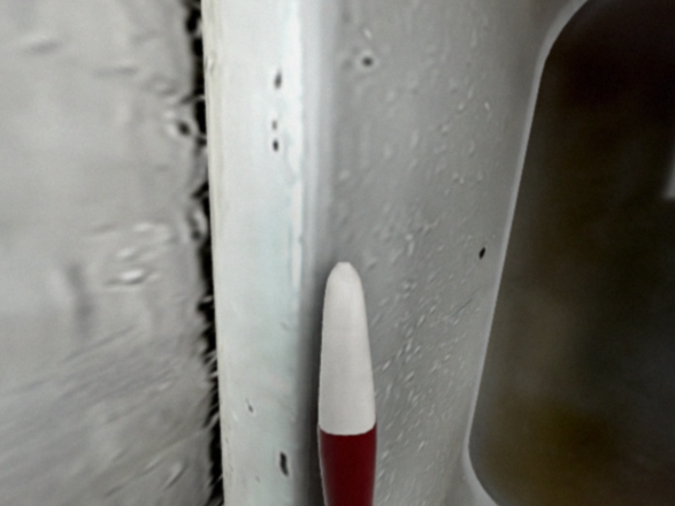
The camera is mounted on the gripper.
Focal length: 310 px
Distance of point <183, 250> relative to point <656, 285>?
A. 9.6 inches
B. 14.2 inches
A

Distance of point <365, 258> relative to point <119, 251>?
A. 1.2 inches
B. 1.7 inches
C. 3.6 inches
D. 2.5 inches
D

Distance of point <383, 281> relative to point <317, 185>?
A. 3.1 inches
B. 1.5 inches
B

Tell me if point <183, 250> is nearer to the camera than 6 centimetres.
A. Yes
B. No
B

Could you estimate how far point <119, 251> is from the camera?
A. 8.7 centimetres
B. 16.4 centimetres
A

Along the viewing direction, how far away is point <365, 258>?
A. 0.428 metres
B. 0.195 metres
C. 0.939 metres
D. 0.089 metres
D

